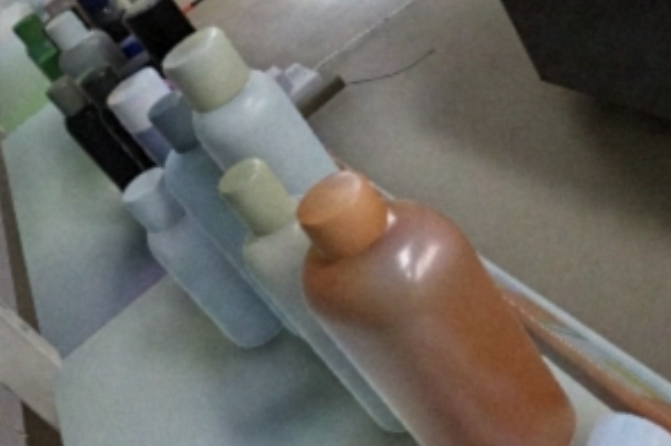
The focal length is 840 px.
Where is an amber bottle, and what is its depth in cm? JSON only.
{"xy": [445, 356], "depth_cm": 39.8}
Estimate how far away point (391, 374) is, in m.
0.421
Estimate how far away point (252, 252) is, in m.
0.465
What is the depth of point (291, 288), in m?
0.469
